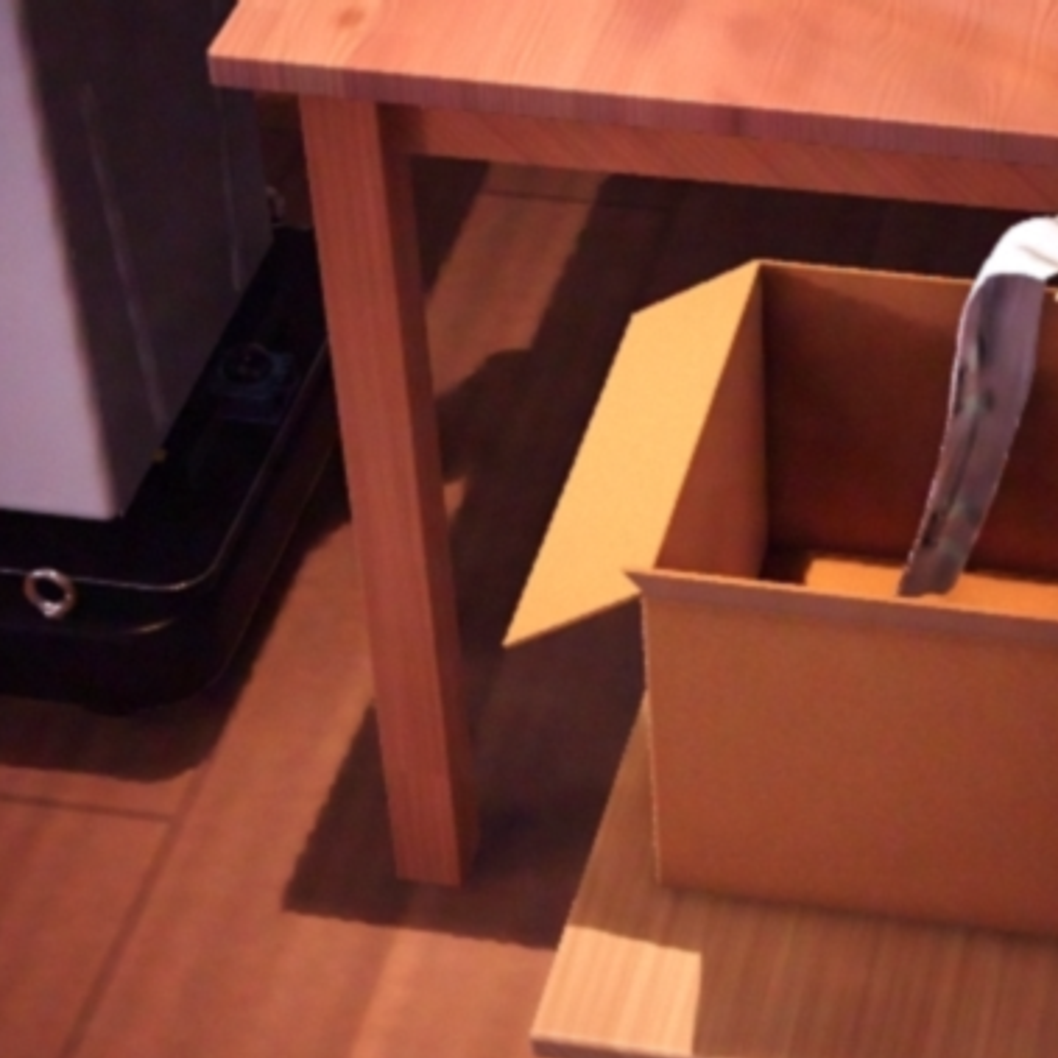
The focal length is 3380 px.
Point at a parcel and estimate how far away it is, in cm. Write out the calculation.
Pixel: (903, 534)
Edge pixels: (865, 912), (949, 279)
Span in the image = √((949 − 865)² + (912 − 279)²) = 639 px
Real span ≈ 38.2 cm
Distance = focal length × real span ÷ span in the image = 3380 × 38.2 ÷ 639 = 202.1 cm
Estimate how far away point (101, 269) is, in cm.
253.7
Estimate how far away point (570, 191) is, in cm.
326.5
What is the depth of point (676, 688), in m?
1.818
